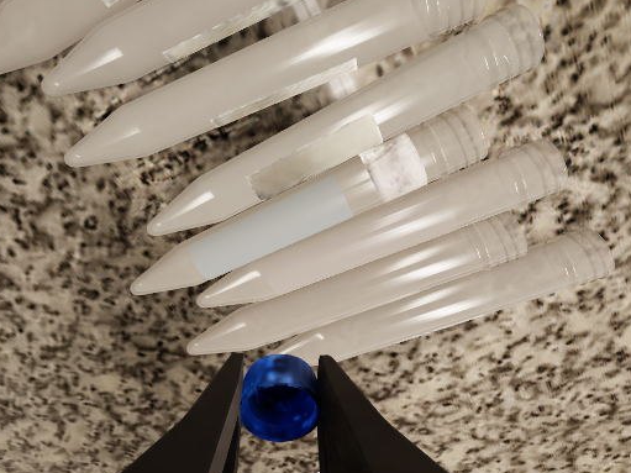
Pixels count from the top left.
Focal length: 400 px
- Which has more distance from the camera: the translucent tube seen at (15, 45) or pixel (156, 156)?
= pixel (156, 156)
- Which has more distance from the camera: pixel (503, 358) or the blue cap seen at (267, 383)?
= pixel (503, 358)
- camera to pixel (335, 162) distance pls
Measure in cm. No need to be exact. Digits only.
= 11
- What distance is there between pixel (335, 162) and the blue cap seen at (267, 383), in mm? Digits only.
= 61
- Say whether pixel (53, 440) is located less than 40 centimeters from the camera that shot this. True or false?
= True.
